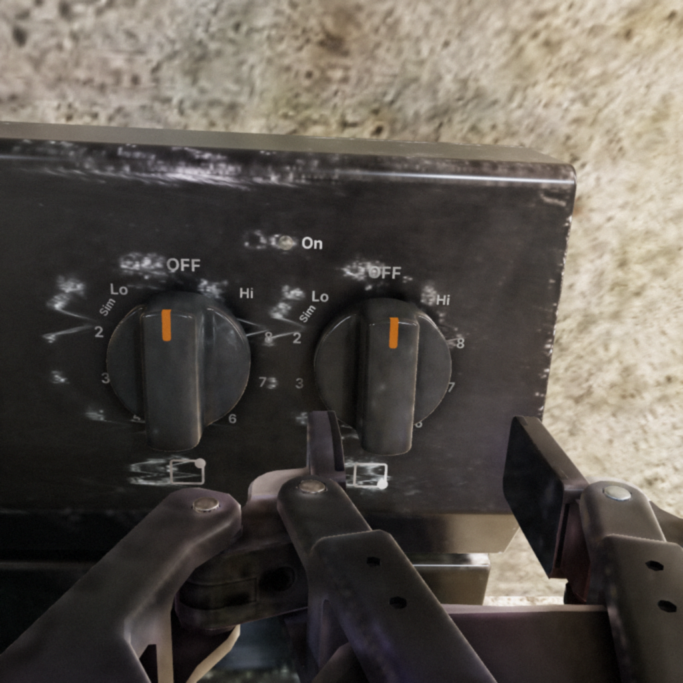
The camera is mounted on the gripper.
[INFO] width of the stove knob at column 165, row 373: 51 mm
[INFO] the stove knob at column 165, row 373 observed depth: 223 mm
